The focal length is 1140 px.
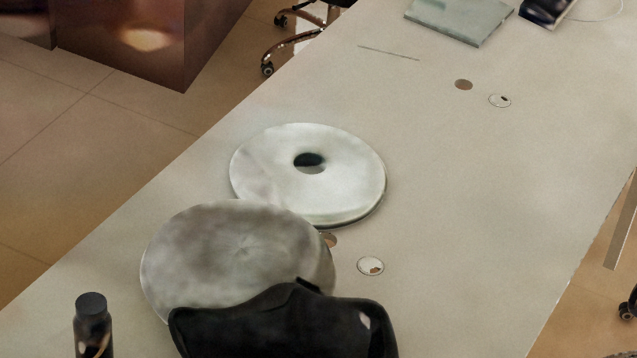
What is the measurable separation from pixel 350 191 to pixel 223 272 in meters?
0.504

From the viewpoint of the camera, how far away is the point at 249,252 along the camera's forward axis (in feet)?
7.922

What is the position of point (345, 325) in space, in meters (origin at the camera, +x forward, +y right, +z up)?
(2.309, 0.054, -0.298)

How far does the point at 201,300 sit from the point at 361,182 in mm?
623

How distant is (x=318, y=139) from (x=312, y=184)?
0.182m

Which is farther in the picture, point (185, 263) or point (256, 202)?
point (256, 202)

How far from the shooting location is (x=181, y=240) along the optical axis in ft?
7.988

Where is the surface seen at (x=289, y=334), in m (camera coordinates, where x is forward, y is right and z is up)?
(2.246, -0.058, -0.307)

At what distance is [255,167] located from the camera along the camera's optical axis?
2796mm

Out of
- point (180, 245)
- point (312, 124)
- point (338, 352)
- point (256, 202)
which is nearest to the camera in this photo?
point (338, 352)

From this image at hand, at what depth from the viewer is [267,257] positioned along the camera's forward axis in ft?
7.910

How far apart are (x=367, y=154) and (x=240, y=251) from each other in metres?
0.586

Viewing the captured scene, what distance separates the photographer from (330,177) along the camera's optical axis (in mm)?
2778

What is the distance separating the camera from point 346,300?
238.5 cm

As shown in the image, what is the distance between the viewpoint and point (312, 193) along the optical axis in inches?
107.65

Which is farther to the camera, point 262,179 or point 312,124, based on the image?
point 312,124

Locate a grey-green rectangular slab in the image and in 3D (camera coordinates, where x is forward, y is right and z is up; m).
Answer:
(477, 37), at (3.379, 0.475, 0.423)

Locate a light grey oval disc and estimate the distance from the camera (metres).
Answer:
(236,262), 2.391 metres

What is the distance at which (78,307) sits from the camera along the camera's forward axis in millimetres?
2108
